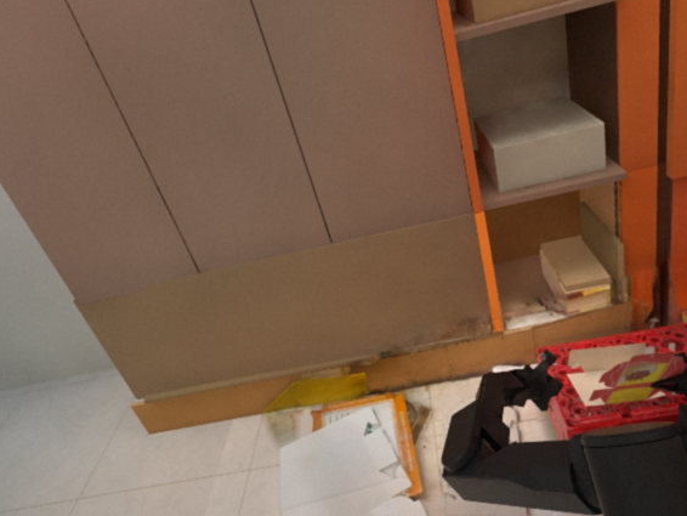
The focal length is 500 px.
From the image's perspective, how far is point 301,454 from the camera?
1.618 m

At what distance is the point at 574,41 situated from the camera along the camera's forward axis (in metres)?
1.496

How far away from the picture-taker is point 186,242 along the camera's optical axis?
1.536m

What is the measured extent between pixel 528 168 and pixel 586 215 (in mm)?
435

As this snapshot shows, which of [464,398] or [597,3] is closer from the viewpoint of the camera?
[597,3]

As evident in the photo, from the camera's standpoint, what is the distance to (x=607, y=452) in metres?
0.623

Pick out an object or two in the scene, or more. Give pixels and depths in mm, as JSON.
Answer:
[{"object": "carton", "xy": [517, 142], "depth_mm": 1375}]

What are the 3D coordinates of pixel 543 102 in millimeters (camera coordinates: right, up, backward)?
(663, 517, -1598)

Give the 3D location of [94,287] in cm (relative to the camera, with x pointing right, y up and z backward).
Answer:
(-78.7, -8.8, -163.9)

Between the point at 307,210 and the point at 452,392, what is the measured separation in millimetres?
800

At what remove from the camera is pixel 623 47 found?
121.1cm

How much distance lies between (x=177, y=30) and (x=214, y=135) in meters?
0.270

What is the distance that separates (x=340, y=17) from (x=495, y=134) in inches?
23.32

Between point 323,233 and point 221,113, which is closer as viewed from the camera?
point 221,113

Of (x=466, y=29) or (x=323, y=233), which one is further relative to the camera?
(x=323, y=233)

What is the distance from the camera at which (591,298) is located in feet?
5.157

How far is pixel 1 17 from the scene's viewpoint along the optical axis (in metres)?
1.225

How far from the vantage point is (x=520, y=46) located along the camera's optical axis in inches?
62.27
